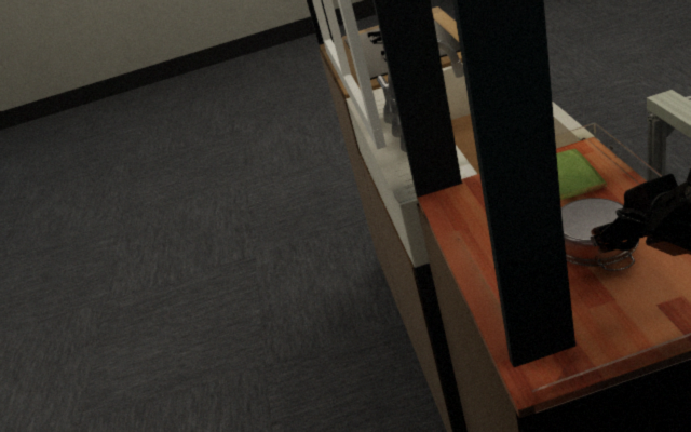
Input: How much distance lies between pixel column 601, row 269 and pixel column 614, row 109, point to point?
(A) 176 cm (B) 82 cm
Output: A
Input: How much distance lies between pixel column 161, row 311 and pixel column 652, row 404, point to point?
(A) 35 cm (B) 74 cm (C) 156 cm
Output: C
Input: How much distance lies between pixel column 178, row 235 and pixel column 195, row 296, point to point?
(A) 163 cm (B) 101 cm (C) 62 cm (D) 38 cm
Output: D
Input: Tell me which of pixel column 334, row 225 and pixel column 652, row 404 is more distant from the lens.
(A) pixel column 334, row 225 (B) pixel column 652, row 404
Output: A
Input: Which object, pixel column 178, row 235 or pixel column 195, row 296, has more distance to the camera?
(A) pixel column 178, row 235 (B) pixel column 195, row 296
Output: A
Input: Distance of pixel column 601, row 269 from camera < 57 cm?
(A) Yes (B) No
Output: B
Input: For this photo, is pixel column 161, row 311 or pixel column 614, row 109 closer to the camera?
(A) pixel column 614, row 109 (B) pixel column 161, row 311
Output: B
